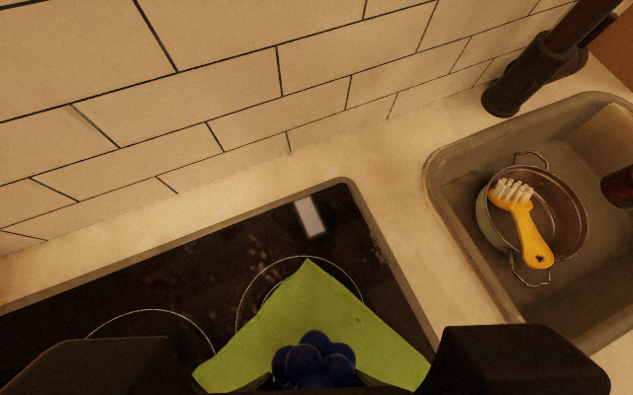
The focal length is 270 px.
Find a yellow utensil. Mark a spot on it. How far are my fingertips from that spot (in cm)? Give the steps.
Where the fingertips would meet: pixel (311, 378), depth ~ 13.9 cm
Yellow utensil: pixel (497, 197), depth ~ 27.5 cm
Forward = object depth - fingertip depth = 27.5 - 13.9 = 13.6 cm
Right of the fingertips ~ 18.9 cm
Down from the fingertips ~ -9.4 cm
Distance = sqrt(forward**2 + right**2 + down**2) = sqrt(13.6**2 + 18.9**2 + (-9.4)**2) = 25.1 cm
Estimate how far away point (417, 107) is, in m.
0.26
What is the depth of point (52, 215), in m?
0.18
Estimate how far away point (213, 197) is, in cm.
22.1
